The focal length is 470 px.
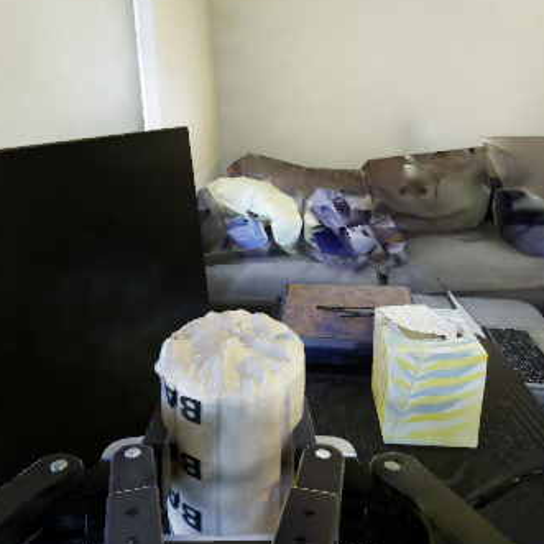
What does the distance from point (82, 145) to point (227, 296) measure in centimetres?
165.7

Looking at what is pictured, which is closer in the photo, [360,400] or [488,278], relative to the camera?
[360,400]

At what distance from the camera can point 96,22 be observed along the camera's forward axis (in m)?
1.294

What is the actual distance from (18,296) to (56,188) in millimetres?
80

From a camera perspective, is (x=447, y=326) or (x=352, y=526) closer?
(x=352, y=526)

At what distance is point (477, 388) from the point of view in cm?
58.3

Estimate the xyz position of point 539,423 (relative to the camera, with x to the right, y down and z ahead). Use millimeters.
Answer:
(343, 187, 655)

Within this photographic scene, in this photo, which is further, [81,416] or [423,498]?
[81,416]

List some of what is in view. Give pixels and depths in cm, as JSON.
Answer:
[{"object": "tissue box", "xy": [416, 350], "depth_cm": 57.4}]

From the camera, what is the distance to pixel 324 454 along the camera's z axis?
14.2 cm

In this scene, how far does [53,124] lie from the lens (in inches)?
44.18

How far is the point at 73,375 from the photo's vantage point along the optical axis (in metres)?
0.360

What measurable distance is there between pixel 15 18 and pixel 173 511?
3.742ft

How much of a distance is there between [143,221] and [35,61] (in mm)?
866

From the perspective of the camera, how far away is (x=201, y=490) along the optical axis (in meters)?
0.155

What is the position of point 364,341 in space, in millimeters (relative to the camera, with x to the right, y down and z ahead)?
(143, 101, 774)

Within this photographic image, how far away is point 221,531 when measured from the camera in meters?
0.159

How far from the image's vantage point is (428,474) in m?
0.134
